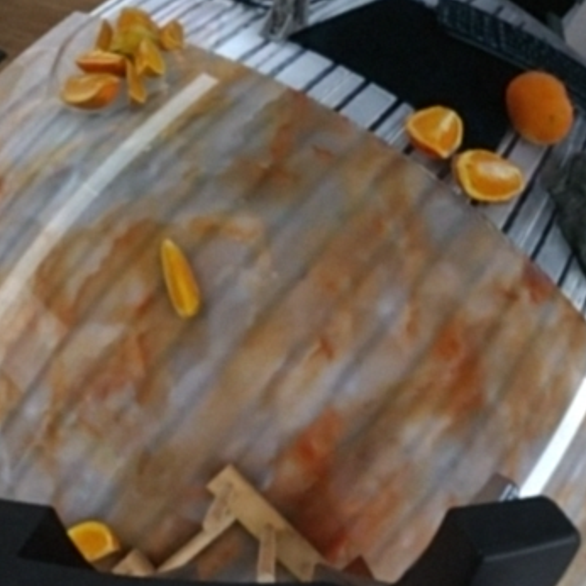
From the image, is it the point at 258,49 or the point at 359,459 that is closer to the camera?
the point at 359,459

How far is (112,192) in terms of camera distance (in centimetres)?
33.9

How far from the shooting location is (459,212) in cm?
35.4

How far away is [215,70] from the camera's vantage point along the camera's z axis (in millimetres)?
385

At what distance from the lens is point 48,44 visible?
1.315 ft

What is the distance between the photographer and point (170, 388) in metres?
0.29

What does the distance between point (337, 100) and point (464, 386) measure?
298 millimetres

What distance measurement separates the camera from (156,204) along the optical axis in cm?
33.7

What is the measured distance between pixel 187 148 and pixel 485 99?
0.34 m

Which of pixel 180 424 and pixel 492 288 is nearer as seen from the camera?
pixel 180 424

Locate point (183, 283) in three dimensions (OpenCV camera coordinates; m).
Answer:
(-0.082, -0.008, 0.295)

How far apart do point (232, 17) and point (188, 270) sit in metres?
0.34

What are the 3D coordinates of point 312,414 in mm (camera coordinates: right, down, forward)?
(16, 93, 297)

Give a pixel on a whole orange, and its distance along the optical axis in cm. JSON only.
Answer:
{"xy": [544, 107], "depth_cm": 33.2}

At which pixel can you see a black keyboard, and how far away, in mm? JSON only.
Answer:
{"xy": [561, 68], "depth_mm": 416}

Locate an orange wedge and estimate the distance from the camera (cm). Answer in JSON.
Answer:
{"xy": [185, 305], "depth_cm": 28.2}

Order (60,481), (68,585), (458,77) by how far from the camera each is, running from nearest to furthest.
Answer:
(68,585) → (60,481) → (458,77)

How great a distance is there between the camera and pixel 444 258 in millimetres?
340

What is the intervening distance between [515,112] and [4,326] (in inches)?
21.88

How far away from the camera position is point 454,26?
409 mm
